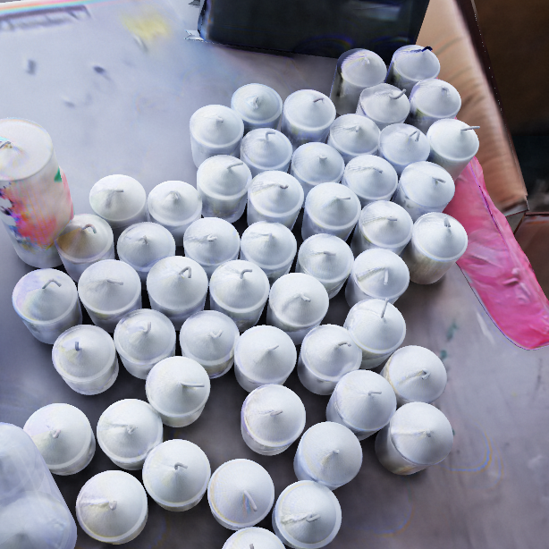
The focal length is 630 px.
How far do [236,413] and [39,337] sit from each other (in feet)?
0.444

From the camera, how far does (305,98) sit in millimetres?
475

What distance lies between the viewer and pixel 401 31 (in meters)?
0.537

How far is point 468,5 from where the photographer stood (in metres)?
0.653

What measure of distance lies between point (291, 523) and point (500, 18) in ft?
2.174

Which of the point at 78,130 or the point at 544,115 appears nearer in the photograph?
the point at 78,130

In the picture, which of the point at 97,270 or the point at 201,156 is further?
the point at 201,156

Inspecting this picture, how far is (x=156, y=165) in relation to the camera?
1.590 feet

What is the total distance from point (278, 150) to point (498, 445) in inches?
9.91

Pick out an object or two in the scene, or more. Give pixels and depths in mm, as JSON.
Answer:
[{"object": "white candle", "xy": [55, 302], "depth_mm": 376}]

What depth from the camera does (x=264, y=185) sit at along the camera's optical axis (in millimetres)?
435

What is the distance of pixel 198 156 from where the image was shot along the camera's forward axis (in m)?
0.471

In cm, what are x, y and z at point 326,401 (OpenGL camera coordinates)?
(3.5, -8.6, -41.3)

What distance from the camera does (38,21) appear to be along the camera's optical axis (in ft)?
1.762

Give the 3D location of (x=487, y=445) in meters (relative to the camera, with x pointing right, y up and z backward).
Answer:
(0.142, -0.115, -0.413)

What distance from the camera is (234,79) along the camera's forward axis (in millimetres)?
535

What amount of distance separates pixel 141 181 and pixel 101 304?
12.9cm
